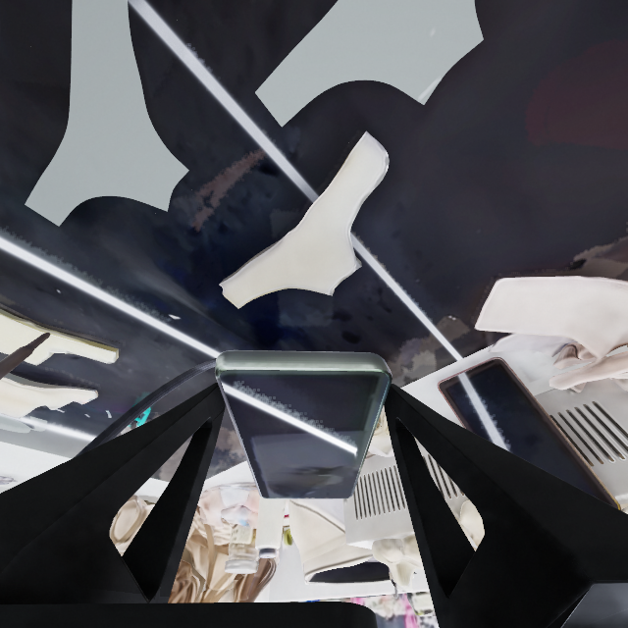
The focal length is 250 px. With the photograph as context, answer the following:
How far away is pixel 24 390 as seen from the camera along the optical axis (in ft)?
0.859

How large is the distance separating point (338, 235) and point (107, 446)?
0.493 ft

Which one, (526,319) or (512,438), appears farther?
(512,438)

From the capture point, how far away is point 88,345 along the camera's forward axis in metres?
0.229

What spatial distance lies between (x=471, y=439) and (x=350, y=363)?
1.80 inches

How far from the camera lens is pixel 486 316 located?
0.718ft

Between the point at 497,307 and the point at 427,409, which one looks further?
the point at 497,307

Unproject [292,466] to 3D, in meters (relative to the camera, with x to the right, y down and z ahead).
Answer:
(-0.014, 0.099, 0.159)

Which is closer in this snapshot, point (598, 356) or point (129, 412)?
point (129, 412)

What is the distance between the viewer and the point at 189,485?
0.085 metres

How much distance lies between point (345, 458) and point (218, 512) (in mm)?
516

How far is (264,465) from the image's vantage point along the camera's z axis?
0.157 metres

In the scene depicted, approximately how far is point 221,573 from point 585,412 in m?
0.741

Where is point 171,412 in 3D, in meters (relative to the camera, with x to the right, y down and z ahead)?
(-0.046, 0.032, 0.079)

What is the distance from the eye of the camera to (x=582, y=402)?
271mm

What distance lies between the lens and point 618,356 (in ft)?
0.686

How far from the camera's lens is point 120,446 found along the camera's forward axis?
0.198ft
